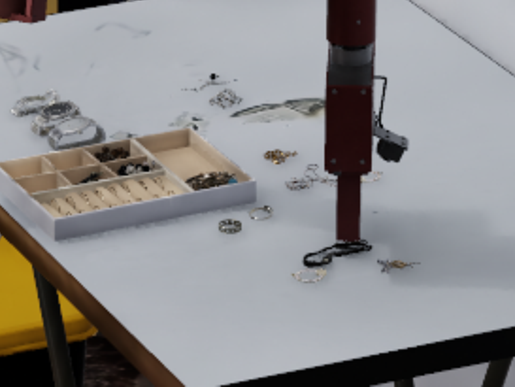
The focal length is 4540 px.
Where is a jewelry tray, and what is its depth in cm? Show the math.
Position in the image: (59, 167)
Opposite edges: (13, 203), (235, 163)
Size in pixels = √((235 - 13)² + (203 - 163)²) = 226 px
Actual size ≈ 22.5 cm
Distance from the camera = focal length × actual size / size in pixels = 4540 × 22.5 / 226 = 452.0 cm
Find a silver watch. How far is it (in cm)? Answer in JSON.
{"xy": [80, 125], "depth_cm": 451.9}
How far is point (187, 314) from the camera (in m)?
4.17
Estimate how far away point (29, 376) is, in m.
5.12
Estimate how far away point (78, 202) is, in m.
4.36
